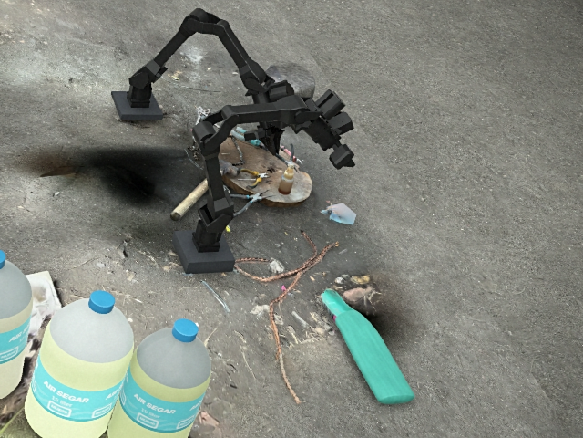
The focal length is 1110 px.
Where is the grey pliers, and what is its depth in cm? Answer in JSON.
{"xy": [247, 205], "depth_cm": 334.9}
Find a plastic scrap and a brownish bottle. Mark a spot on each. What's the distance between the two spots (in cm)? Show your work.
Plastic scrap: at (339, 213), depth: about 349.6 cm
Brownish bottle: at (288, 175), depth: about 338.2 cm
Gap in the image plane: about 19.8 cm
Depth gap = 349.6 - 338.2 = 11.4 cm
Straight-line distance = sqrt(gap in the image plane^2 + depth gap^2) = sqrt(19.8^2 + 11.4^2) = 22.8 cm
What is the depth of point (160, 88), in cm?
379.8
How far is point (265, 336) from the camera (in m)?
2.97
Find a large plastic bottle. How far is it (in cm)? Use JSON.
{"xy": [165, 378], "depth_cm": 232.7}
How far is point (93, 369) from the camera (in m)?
2.32
